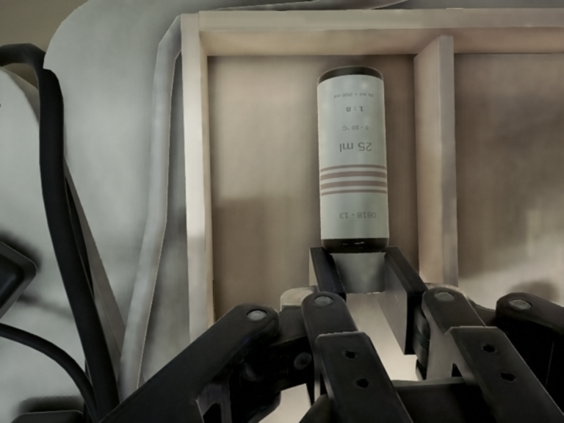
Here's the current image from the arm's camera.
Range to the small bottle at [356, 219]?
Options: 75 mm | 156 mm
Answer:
156 mm
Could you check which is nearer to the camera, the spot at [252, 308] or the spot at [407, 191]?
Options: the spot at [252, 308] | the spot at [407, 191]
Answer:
the spot at [252, 308]
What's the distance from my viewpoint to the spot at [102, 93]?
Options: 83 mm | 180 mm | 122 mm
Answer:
180 mm
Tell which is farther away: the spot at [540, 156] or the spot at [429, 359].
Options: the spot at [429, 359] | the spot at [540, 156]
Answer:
the spot at [540, 156]
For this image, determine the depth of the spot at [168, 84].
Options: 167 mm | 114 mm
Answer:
167 mm
